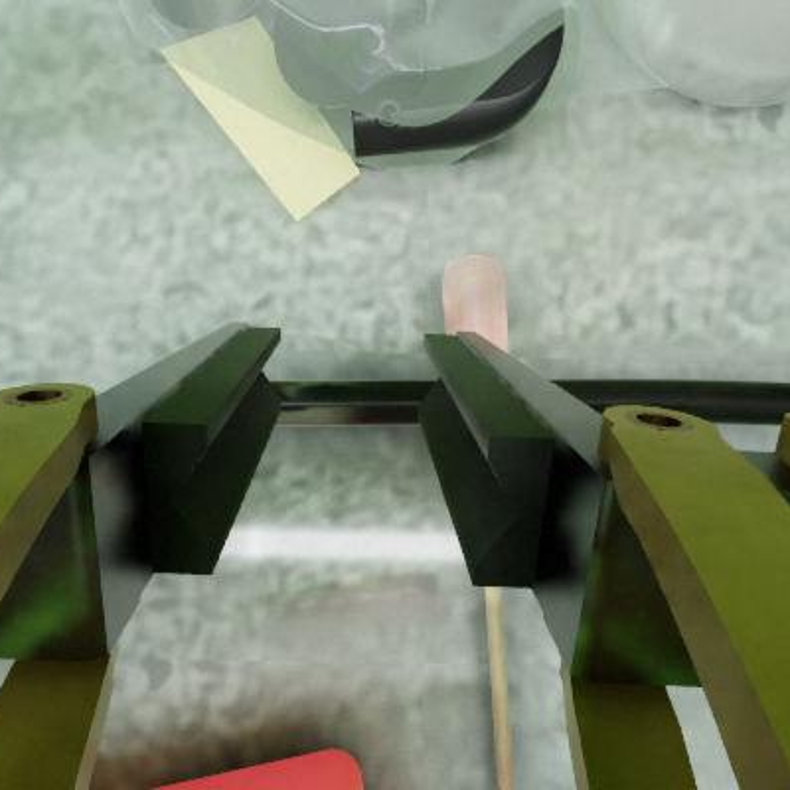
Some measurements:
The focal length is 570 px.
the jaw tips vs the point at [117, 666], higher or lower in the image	higher
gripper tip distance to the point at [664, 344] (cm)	12.7
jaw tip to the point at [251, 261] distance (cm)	8.2
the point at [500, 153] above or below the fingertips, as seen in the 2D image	above
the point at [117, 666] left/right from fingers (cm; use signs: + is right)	-7.3
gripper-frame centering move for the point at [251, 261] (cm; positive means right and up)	(-3.5, 2.2)
